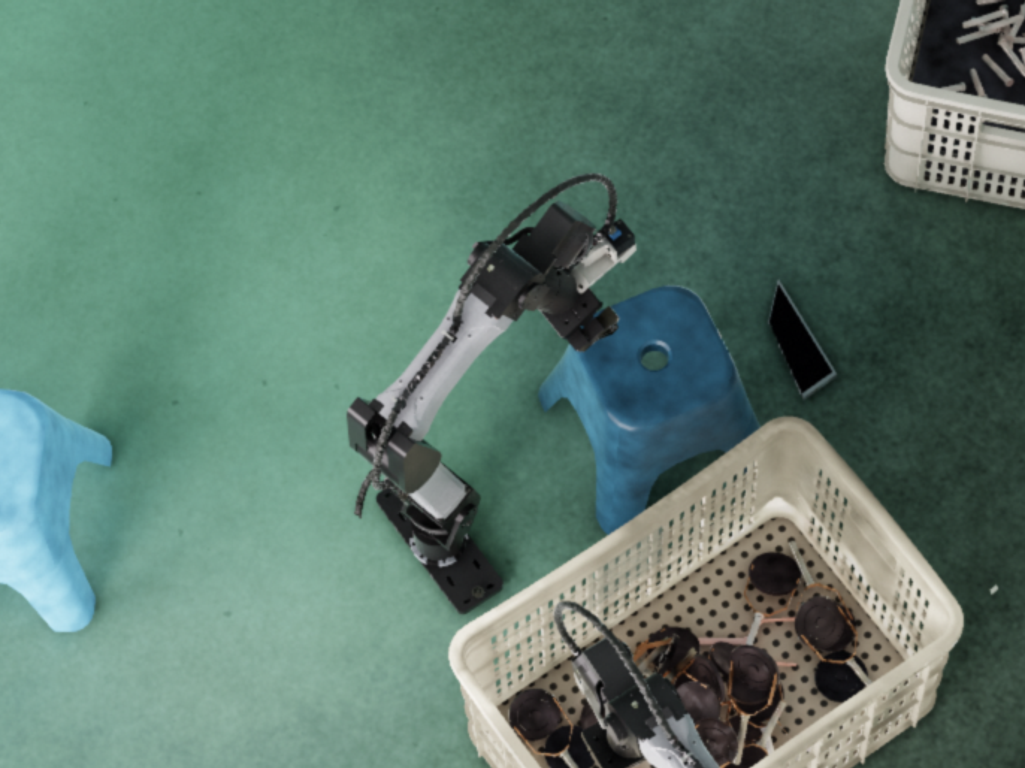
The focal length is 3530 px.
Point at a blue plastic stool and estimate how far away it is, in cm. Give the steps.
Location: (23, 538)
Edge pixels: (15, 590), (22, 391)
Apparent size = sqrt((22 - 15)**2 + (590 - 391)**2) = 199 px
Real size ~ 24.8 cm
Depth = focal length * real size / apparent size = 3530 * 24.8 / 199 = 439.9 cm
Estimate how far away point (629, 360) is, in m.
4.366
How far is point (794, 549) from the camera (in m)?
4.479
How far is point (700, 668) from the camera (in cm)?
436.1
